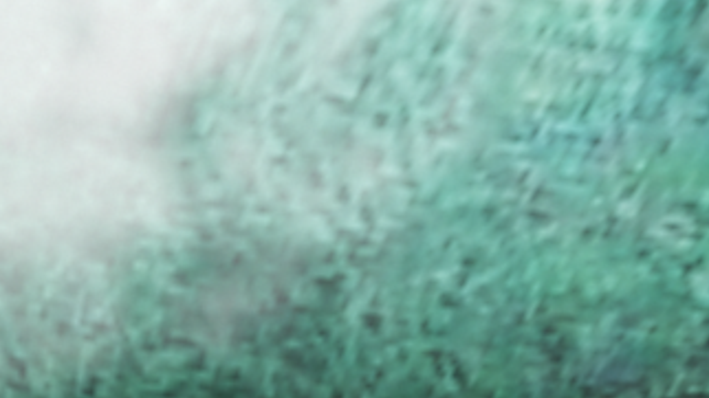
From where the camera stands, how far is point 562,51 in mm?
39

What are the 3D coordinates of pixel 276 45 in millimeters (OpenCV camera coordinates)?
(-2, -4, 39)

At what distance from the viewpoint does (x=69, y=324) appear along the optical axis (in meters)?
0.046

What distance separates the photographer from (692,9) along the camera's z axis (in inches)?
1.52

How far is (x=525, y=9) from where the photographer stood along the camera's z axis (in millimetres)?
38

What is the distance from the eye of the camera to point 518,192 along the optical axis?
0.141 feet

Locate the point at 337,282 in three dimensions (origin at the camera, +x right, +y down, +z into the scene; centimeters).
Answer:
(-0.1, 0.3, 4.5)

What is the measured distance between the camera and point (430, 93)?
0.133 ft

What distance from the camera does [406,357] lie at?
0.047 m

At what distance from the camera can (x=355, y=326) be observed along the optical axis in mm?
46

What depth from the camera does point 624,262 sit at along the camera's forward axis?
45mm

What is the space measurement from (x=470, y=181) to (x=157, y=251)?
11mm

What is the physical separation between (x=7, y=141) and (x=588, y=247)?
0.062 feet

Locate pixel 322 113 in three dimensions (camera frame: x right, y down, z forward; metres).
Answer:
(-0.001, -0.003, 0.041)
